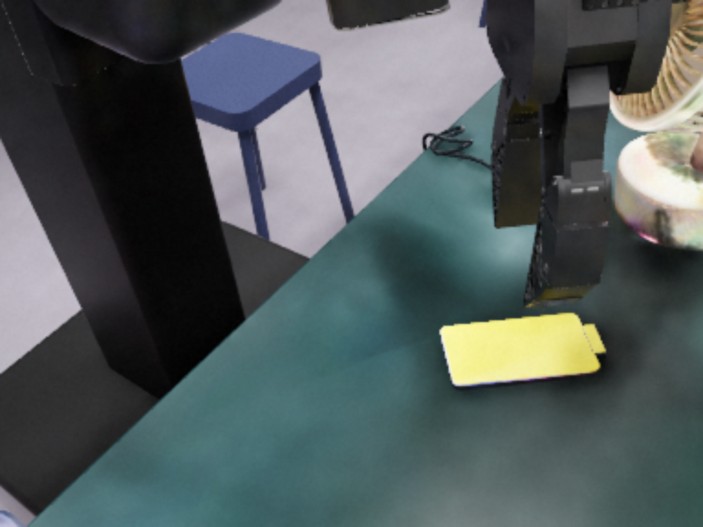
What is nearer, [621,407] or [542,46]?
[542,46]

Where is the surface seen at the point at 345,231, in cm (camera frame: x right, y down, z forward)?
(-0.5, -2.7, 58.0)

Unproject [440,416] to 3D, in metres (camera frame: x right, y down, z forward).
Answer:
(0.056, 0.097, 0.441)

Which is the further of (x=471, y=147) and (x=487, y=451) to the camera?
(x=471, y=147)

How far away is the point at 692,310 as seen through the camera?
49.3cm

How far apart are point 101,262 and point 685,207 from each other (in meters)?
0.616

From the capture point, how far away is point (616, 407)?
0.439 metres

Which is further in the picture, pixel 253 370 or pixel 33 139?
pixel 33 139

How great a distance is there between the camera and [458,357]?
0.462m

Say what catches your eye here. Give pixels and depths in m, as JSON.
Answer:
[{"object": "black cable", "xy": [445, 152], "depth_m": 0.642}, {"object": "stool", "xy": [237, 66], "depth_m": 1.423}, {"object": "flat yellow rectangle", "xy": [548, 346], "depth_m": 0.464}]

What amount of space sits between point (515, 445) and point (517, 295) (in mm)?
127

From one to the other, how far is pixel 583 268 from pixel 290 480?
0.210 metres

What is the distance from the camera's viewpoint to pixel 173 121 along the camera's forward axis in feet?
2.456

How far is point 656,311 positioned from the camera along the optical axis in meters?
0.494

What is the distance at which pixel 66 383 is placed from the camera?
103.0 cm

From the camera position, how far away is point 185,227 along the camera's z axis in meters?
0.826

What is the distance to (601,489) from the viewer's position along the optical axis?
399 millimetres

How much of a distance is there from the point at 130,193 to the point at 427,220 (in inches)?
13.26
